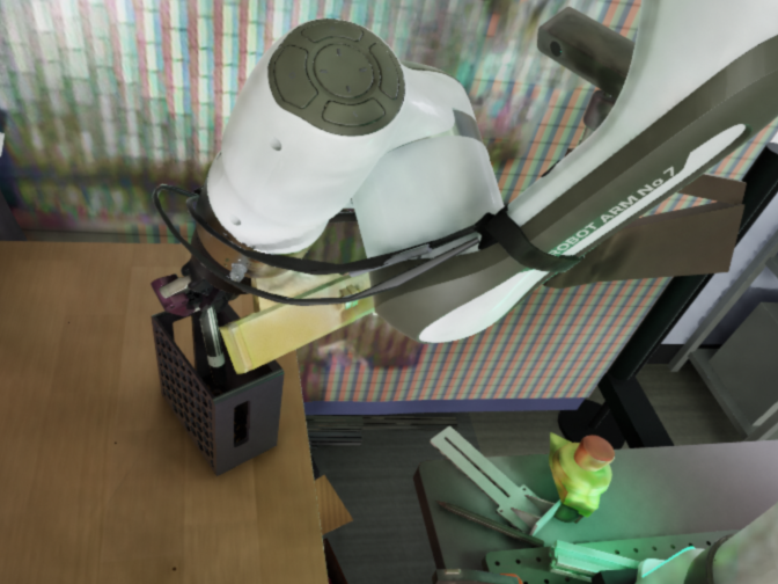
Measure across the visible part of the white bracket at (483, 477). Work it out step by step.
Actual size: about 17.2 cm
Opposite edges: (429, 441), (547, 520)
Size in pixels = sqrt((547 - 429)^2 + (520 - 441)^2) = 142 px
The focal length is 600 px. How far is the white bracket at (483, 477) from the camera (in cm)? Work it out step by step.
Depth = focal length * actual size / size in pixels = 600 * 17.2 / 142 = 72.7 cm
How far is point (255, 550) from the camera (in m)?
0.616
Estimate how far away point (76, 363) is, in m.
0.741
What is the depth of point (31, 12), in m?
0.859
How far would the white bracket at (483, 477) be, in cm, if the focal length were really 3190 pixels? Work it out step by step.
Depth = focal length * actual size / size in pixels = 3190 * 17.2 / 142 = 386.4 cm
